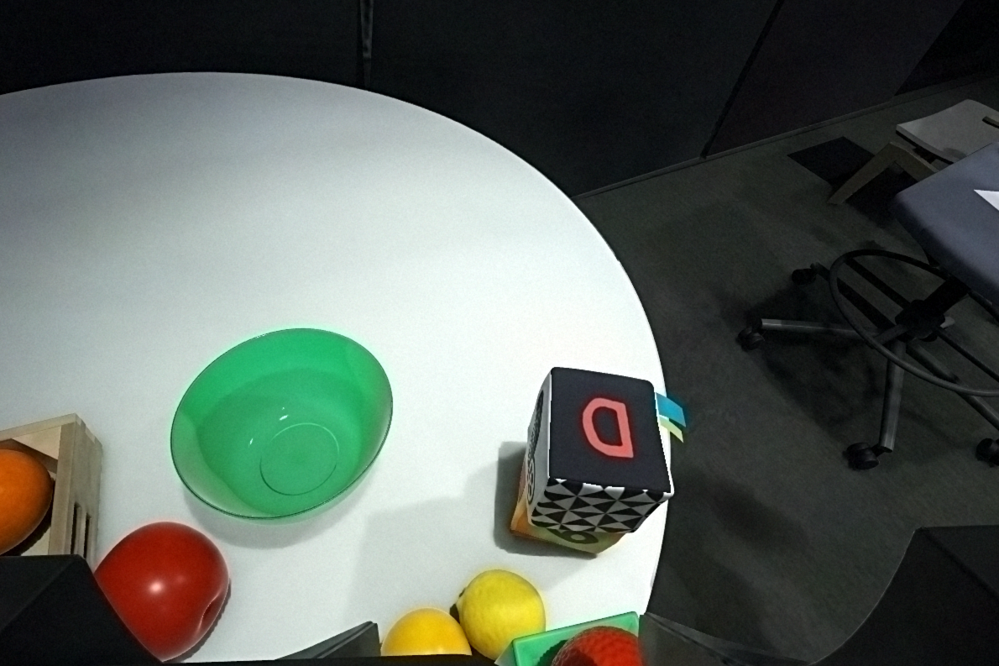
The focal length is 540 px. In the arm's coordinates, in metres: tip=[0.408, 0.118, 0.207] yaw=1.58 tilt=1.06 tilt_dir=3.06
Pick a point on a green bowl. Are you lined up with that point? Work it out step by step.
Green bowl: at (309, 427)
Spot straight below the gripper: below the image
Gap right in the image ≈ -0.123 m
Gap up in the image ≈ 0.202 m
Image right, in the arm's axes = (cos(yaw), sin(yaw)) = (cos(1.58), sin(1.58)) = (-0.009, 1.000)
Image up, in the arm's axes = (-sin(yaw), cos(yaw)) = (-1.000, -0.009)
Move = gap right × image right + gap up × image up = -0.123 × (-0.009, 1.000) + 0.202 × (-1.000, -0.009) = (-0.201, -0.125) m
Goal = tip + move = (0.408, 0.118) + (-0.201, -0.125) = (0.207, -0.007) m
Distance to move = √((-0.201)² + (-0.125)²) = 0.237 m
Lined up (within 0.02 m)? 0.237 ≥ 0.02, so no
